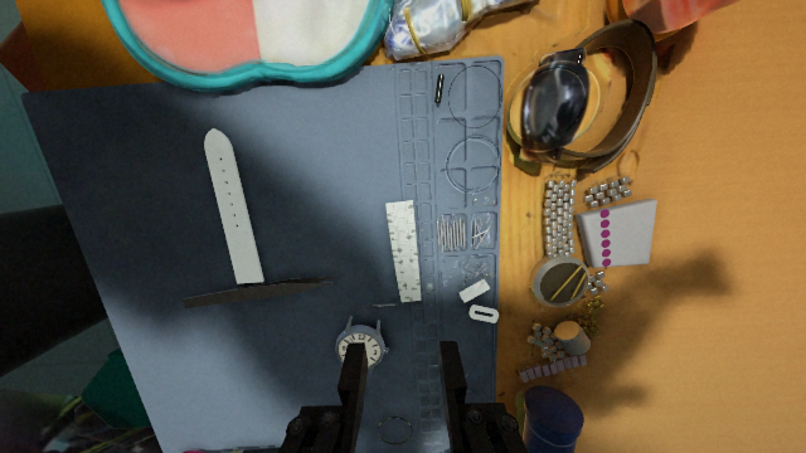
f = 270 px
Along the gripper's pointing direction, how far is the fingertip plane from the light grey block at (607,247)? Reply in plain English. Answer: I'd say 70 mm.
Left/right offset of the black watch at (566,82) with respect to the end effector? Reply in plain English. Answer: Looks like 81 mm right.
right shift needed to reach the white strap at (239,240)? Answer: no
